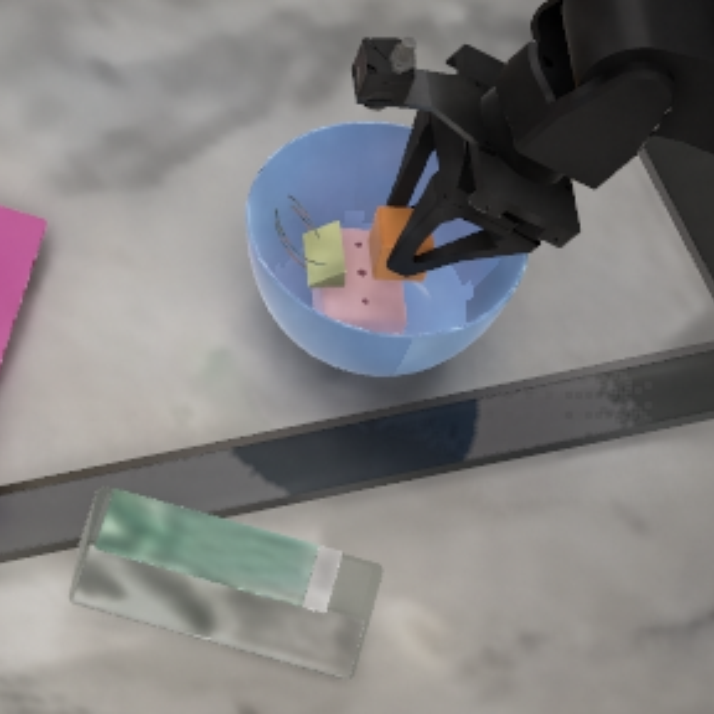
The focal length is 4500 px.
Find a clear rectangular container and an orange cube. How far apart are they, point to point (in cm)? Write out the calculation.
Clear rectangular container: at (142, 544), depth ≈ 220.1 cm
Orange cube: at (390, 221), depth ≈ 231.6 cm
Offset in the image plane ≈ 20.4 cm
Depth offset = 231.6 - 220.1 = 11.5 cm
Straight-line distance = √(offset in the image plane² + depth offset²) = √(20.4² + 11.5²) = 23.4 cm
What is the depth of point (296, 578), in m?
2.20
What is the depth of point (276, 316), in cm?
232.4
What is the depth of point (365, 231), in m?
2.38
